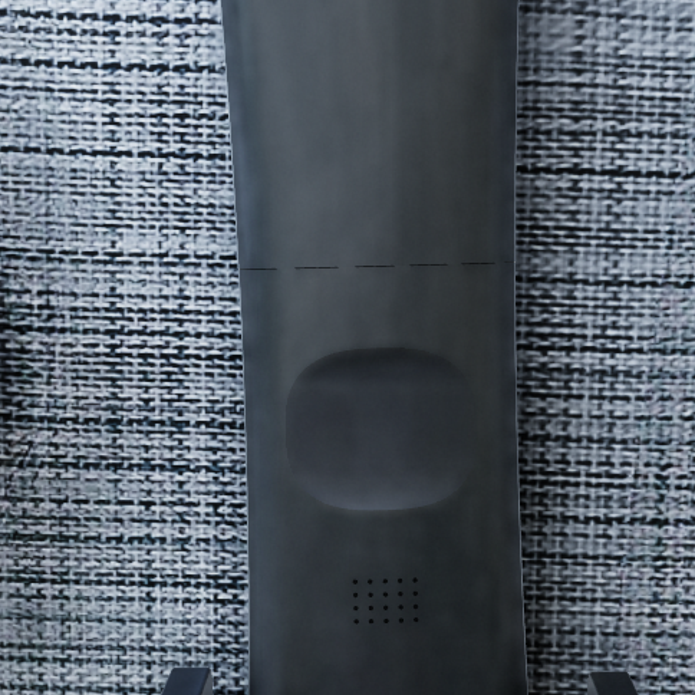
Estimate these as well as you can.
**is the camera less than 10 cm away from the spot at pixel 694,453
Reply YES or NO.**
NO

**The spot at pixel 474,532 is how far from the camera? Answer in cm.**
Roughly 16.8 cm

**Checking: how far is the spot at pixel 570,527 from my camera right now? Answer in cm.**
Roughly 19.3 cm

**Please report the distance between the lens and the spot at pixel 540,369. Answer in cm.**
Roughly 19.0 cm

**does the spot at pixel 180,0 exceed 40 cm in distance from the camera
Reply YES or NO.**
NO

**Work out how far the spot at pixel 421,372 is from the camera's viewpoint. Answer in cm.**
Roughly 16.5 cm

